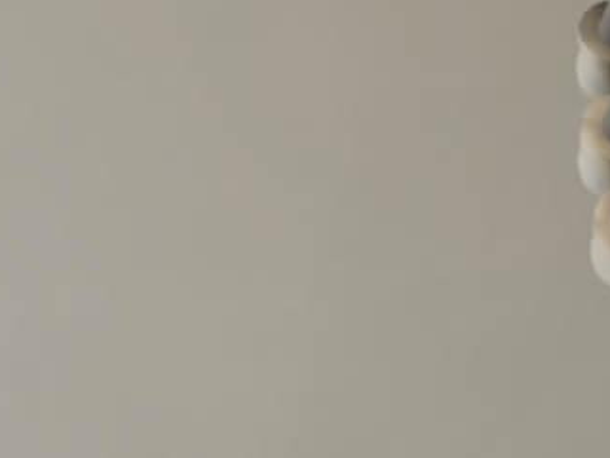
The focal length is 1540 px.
How far from the camera would you say the spot at pixel (137, 99) is? In inches, please.
=> 11.4 inches
How far from the camera would you say the spot at pixel (209, 268) is? In inches, please.
=> 10.9 inches
How far from the camera would you say the spot at pixel (455, 320) is? In inches, please.
=> 10.9 inches
How far from the camera would you say the spot at pixel (263, 354) is? In inches, please.
=> 10.7 inches
How far from the camera would you say the spot at pixel (510, 449) is? In inches, please.
=> 10.6 inches
How far from the camera would you say the spot at pixel (329, 202) is? In inches, please.
=> 11.2 inches
camera to the spot at pixel (270, 122) distance pls
In inches, please.
=> 11.4 inches
